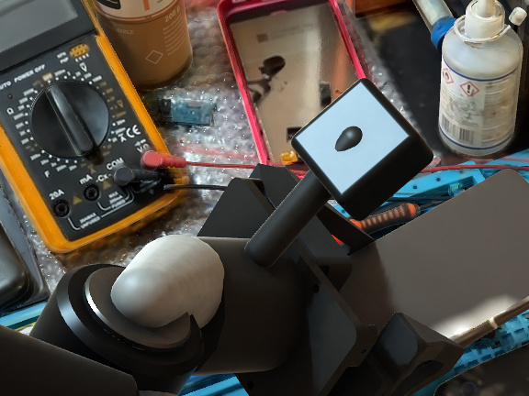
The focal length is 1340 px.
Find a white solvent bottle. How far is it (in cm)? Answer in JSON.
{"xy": [492, 115], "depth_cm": 78.7}
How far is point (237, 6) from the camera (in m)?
0.887
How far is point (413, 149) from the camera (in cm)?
52.4
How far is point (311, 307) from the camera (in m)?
0.556
